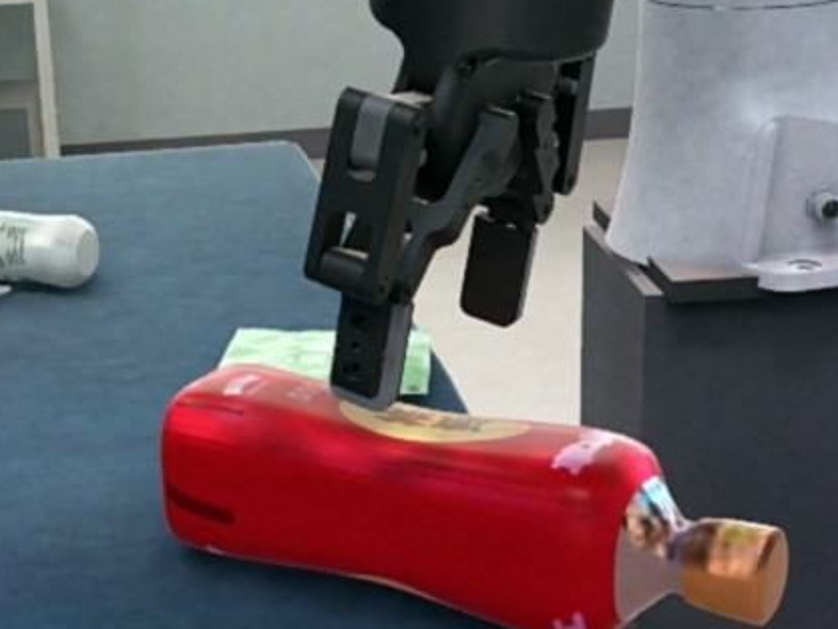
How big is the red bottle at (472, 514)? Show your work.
True span ≈ 18.8 cm
Edge pixels: (161, 452), (683, 556)
Apparent span = √((683 - 161)² + (556 - 452)²) = 532 px
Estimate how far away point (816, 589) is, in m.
0.981
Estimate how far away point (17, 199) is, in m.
1.173
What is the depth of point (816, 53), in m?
0.904
